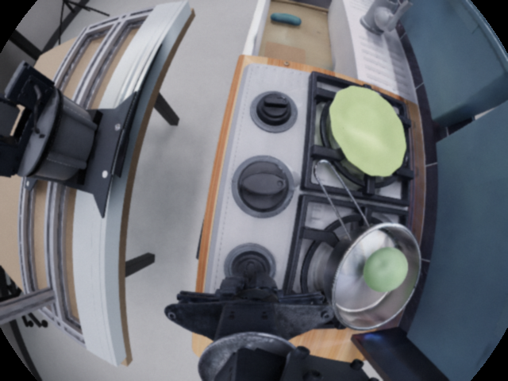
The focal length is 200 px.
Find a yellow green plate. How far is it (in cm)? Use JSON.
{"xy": [363, 109], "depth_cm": 17.3}
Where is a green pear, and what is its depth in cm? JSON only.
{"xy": [386, 264], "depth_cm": 12.5}
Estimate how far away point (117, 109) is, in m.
0.18
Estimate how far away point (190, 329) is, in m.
0.10
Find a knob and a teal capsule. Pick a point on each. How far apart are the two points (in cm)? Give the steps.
Knob: pixel (262, 177), depth ≈ 16.4 cm
Teal capsule: pixel (294, 20), depth ≈ 30.8 cm
Offset in the image plane ≈ 36.0 cm
Depth offset = 30.8 - 16.4 = 14.4 cm
Total distance = sqrt(offset in the image plane^2 + depth offset^2) = sqrt(36.0^2 + 14.4^2) = 38.8 cm
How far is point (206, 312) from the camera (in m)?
0.10
